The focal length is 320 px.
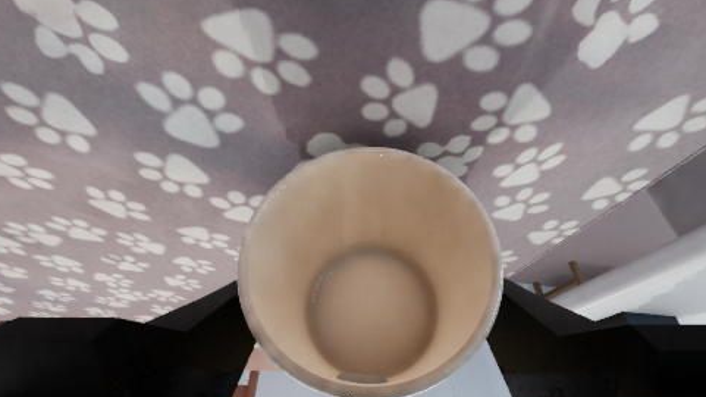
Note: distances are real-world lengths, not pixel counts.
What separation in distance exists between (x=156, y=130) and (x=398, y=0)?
0.107 metres

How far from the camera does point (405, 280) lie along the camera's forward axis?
0.168 meters

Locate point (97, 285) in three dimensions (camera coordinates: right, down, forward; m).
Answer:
(-0.223, 0.075, 0.289)

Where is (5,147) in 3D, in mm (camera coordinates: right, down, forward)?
(-151, -23, 141)

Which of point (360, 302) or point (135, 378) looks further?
point (360, 302)

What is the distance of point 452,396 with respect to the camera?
163.9 cm

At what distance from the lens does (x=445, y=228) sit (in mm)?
129

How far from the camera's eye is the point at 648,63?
0.350ft

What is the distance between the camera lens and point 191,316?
0.091m

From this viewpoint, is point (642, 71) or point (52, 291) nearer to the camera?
point (642, 71)

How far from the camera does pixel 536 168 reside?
0.491ft

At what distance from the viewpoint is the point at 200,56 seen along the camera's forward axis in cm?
11.2

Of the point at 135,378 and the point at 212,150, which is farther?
the point at 212,150

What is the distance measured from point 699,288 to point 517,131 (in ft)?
0.751

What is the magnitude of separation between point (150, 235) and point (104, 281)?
11.8cm

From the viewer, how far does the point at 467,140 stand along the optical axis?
0.430 ft

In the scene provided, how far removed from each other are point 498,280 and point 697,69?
10.6cm
